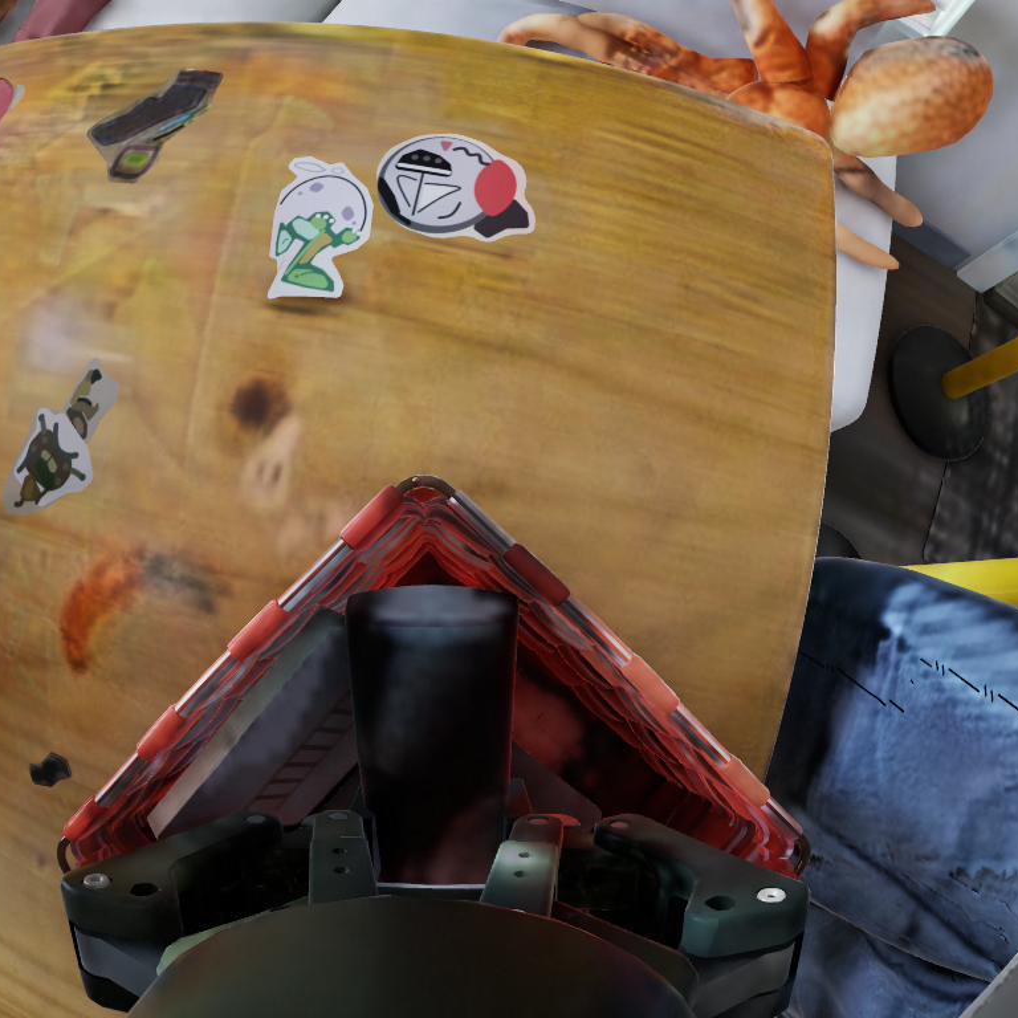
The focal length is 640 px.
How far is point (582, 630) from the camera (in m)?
0.123
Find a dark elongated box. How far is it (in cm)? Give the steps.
Pixel: (450, 830)
Edge pixels: (355, 735), (511, 735)
Apparent span = 511 - 355 = 156 px
True span ≈ 3.7 cm
Distance = focal length · true span / apparent span = 640 · 3.7 / 156 = 15.2 cm
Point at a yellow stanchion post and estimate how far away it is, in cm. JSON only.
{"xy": [933, 407], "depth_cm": 112.7}
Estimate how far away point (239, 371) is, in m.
0.213
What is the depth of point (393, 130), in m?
0.225
